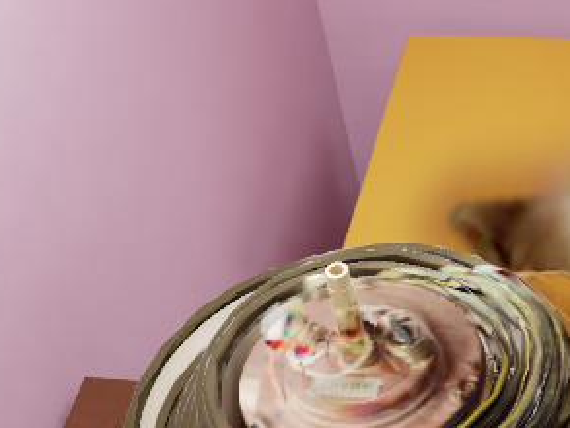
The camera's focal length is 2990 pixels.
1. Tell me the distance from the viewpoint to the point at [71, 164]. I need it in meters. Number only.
2.52
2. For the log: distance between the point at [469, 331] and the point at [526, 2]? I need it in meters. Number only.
0.94
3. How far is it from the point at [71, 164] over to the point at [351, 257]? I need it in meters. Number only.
0.33
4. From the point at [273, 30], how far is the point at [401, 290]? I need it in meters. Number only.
0.81
